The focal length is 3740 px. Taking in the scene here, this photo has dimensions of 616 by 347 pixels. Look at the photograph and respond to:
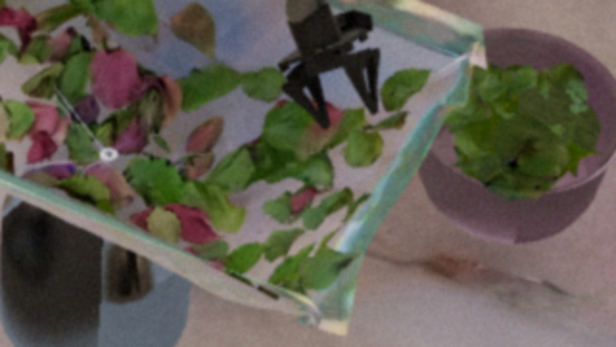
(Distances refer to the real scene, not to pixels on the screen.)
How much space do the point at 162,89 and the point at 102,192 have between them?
183mm

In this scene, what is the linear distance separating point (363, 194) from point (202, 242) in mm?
231

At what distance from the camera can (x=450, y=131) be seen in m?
5.13

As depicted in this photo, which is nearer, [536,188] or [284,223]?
[284,223]

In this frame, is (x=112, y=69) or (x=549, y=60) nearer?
(x=112, y=69)

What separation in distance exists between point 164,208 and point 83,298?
0.542 feet

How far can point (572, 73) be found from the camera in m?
5.18

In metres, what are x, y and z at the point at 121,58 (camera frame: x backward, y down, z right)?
(-4.805, -0.148, -0.239)

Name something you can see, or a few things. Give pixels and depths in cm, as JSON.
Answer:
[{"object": "brownish green leaf", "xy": [196, 16], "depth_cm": 480.2}, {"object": "leaves", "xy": [517, 135], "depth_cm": 506.1}]

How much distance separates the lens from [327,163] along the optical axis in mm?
4699

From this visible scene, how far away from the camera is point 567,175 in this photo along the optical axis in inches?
206.03

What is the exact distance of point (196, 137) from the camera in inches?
189.64

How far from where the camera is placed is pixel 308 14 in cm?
456.4

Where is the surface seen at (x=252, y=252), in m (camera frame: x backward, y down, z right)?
(-4.651, 0.098, -0.069)

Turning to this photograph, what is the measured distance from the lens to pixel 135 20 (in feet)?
15.81

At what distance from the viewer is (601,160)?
5.19m

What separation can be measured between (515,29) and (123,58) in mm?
657
